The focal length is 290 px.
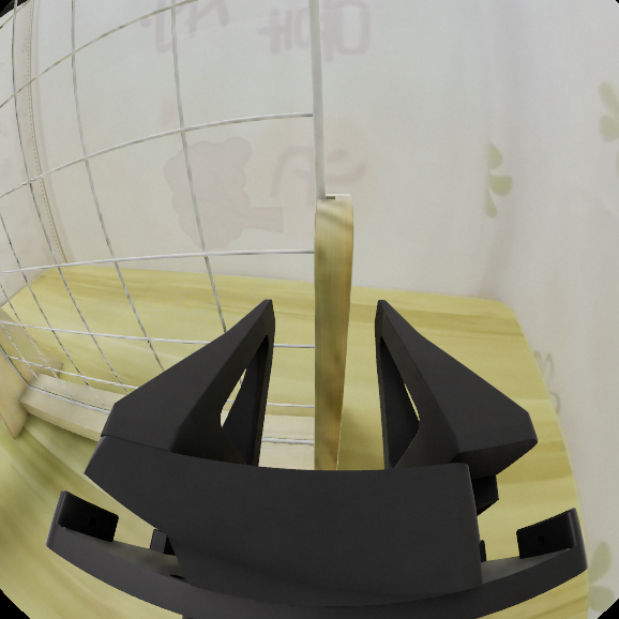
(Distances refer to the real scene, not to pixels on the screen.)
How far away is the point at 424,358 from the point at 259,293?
36.3 cm

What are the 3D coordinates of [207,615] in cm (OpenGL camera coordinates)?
(-1.5, -4.3, -2.3)

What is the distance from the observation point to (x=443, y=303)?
38.0cm

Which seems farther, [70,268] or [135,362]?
[70,268]

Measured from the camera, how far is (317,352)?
109mm

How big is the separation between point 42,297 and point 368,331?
0.653m

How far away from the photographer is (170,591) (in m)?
0.025

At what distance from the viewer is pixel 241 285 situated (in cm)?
43.7

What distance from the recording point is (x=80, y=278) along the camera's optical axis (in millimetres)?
495

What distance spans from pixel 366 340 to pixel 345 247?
255 millimetres

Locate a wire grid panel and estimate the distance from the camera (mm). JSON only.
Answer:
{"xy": [319, 141], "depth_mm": 83}

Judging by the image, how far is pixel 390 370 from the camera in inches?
4.03

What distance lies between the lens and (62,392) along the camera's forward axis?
0.751 ft

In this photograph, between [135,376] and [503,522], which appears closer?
[503,522]

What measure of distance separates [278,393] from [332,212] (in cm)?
22.0

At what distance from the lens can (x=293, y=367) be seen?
0.300 m

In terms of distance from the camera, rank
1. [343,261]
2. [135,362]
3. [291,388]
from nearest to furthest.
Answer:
[343,261] < [291,388] < [135,362]

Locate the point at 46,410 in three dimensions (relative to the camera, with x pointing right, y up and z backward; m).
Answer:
(-0.274, -0.108, -0.207)
